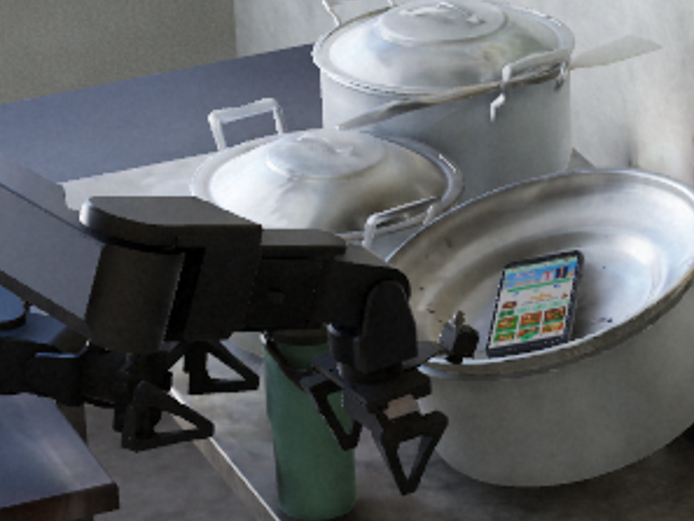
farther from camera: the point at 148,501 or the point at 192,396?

the point at 148,501

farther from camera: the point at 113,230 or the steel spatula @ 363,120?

the steel spatula @ 363,120

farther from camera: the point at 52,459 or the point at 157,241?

the point at 52,459

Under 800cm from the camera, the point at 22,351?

yep

